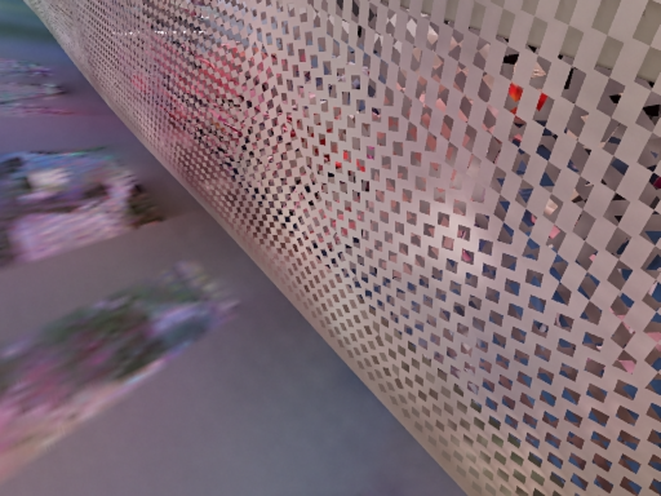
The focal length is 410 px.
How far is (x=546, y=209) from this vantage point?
0.47 meters

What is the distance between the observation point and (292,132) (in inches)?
21.31

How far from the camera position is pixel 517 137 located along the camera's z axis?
0.63 metres

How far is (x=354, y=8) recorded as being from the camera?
1.89 meters

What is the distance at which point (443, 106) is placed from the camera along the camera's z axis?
0.900ft

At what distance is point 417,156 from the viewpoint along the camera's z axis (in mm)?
295

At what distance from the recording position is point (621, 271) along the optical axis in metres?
0.41

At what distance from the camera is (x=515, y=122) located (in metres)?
0.68
